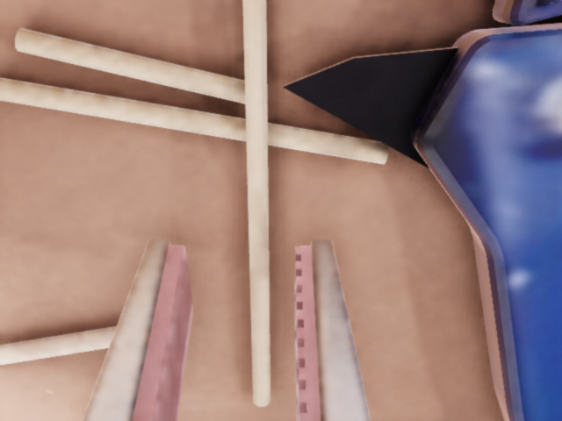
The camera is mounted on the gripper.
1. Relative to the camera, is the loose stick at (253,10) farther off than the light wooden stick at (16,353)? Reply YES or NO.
NO.
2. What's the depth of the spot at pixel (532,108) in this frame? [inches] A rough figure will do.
4 in.
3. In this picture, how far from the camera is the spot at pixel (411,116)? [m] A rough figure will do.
0.12 m.
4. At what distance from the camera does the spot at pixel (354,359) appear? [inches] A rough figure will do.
4 in.
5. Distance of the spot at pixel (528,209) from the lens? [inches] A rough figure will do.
5 in.
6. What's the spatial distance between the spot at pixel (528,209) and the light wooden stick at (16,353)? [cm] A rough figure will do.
12 cm.
